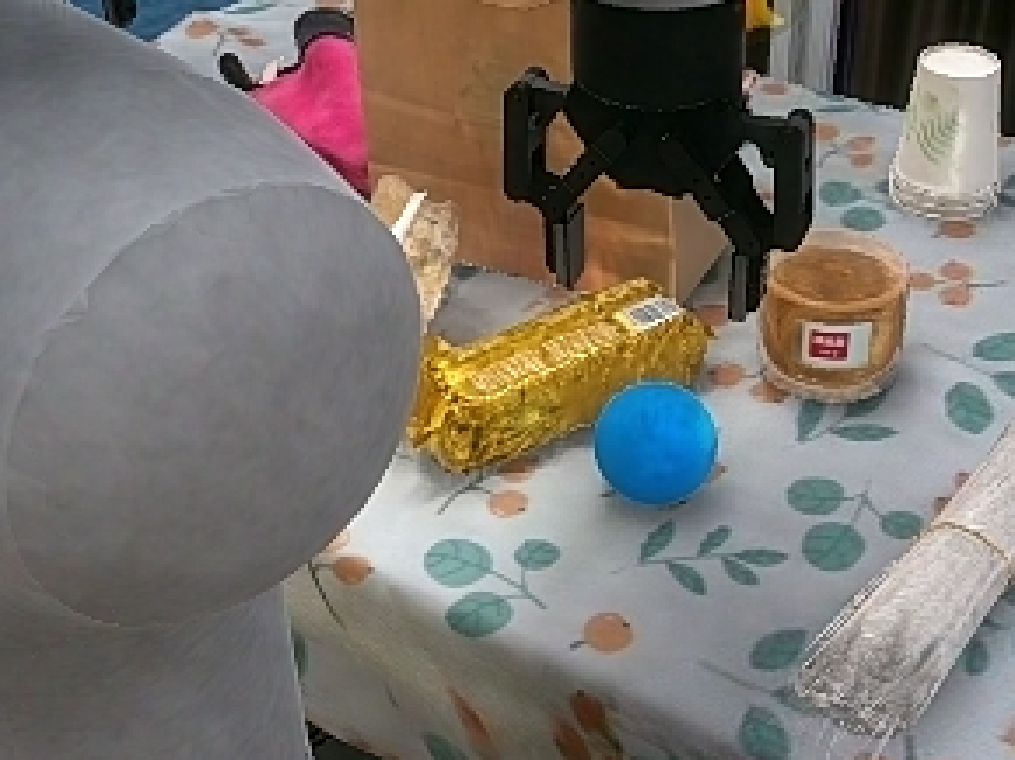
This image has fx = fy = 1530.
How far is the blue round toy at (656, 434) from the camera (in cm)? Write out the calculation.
Actual span ≈ 6.0 cm
Endpoints: (656, 382), (656, 503)
Span in the image = 503 - 382 = 121 px
Depth = focal length * actual span / span in the image = 1530 * 6.0 / 121 = 75.9 cm
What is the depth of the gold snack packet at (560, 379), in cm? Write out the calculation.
Actual span ≈ 6.2 cm
Endpoints: (538, 319), (578, 426)
Span in the image = sqrt((578 - 538)^2 + (426 - 319)^2) = 114 px
Depth = focal length * actual span / span in the image = 1530 * 6.2 / 114 = 83.2 cm
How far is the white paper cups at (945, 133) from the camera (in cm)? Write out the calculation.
Actual span ≈ 10.2 cm
Endpoints: (945, 46), (945, 199)
Span in the image = 199 - 46 = 153 px
Depth = focal length * actual span / span in the image = 1530 * 10.2 / 153 = 102.0 cm
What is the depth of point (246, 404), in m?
0.267
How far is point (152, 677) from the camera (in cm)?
36.3
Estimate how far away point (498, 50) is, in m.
0.866
